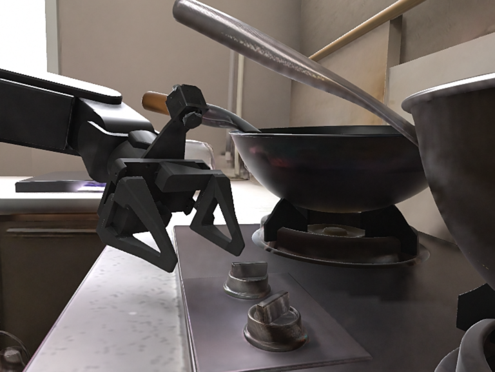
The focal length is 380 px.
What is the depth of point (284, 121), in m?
1.630
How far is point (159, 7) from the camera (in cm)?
148.9
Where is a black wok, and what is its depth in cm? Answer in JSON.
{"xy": [384, 172], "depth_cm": 41.2}
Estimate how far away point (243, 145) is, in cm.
49.0
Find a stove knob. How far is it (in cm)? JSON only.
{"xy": [240, 285], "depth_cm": 34.2}
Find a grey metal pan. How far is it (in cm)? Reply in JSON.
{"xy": [439, 110], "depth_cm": 15.1}
